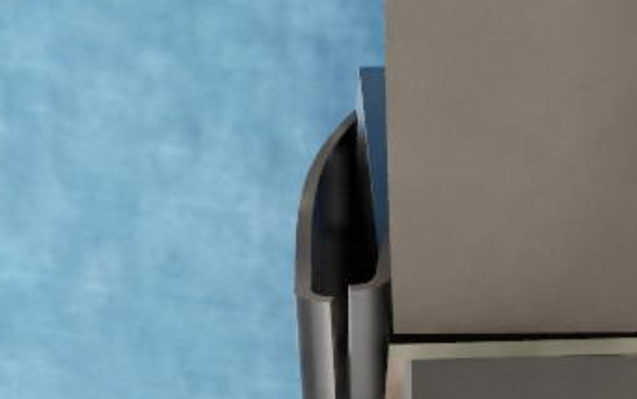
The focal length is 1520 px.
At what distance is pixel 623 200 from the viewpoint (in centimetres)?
12.2

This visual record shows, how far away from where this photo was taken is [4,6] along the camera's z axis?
22.4cm

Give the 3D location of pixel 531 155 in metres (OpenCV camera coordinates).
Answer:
(0.017, -0.003, 0.120)

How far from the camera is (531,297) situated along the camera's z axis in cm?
12.9

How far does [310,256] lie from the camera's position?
143 mm

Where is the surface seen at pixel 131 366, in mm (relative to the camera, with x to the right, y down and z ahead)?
(-30, 26, 242)

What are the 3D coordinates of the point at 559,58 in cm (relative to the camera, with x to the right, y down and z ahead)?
(1.8, -1.1, 11.4)

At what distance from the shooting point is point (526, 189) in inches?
4.80

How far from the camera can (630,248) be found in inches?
4.94

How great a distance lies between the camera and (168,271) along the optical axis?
0.24 metres

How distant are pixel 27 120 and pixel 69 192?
0.041 ft

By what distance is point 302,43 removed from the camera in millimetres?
221

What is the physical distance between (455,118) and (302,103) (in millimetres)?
108

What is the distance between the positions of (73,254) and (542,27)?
13.7cm

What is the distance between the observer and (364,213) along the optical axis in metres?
0.18

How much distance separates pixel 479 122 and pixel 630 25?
0.01 m
